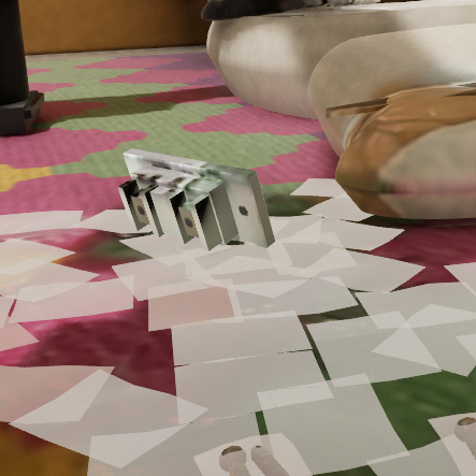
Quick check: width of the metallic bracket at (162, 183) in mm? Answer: ~23 mm
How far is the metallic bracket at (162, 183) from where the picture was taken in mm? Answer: ~238 mm
